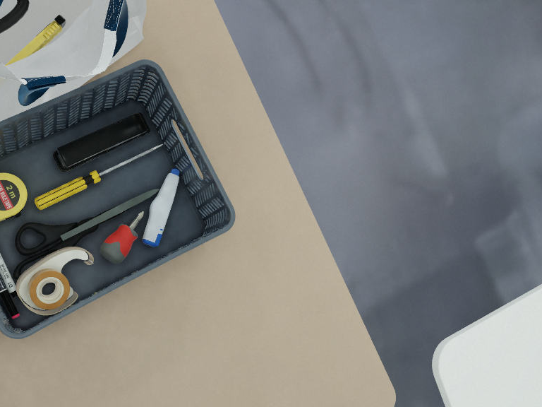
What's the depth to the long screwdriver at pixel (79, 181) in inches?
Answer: 35.7 inches.
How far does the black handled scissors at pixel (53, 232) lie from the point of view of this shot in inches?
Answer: 35.1 inches.
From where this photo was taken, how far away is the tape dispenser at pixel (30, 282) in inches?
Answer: 33.8 inches.
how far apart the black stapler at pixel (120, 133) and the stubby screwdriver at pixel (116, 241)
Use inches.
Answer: 5.4 inches.
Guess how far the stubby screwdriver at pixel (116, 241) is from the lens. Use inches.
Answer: 35.3 inches.
